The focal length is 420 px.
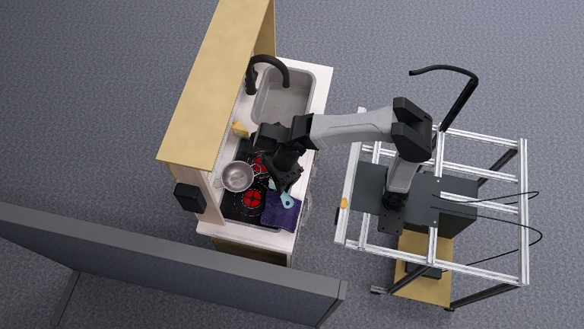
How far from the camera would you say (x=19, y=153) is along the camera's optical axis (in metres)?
2.004

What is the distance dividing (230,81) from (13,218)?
2.046ft

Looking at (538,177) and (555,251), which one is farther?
(538,177)

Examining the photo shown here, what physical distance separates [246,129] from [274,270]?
0.529 metres

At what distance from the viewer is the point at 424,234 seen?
177.5 cm

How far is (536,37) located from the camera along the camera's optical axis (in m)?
2.358

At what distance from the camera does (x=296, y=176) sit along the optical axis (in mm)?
1097

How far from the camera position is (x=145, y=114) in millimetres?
2106

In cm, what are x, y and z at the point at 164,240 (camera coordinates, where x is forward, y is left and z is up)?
(99.1, 29.9, -17.7)

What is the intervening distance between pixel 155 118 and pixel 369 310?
4.403ft

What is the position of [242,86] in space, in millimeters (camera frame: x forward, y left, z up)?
(1380, 163, 255)

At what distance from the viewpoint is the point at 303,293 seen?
99.0 centimetres

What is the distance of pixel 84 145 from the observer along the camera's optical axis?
2.028 meters

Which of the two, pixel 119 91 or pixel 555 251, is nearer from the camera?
pixel 555 251

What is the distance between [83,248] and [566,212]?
1.969 metres

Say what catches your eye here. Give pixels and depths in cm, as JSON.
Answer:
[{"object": "silver metal container", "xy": [236, 177], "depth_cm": 126.6}]

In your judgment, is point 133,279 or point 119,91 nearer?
point 133,279

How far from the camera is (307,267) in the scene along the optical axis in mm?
1795
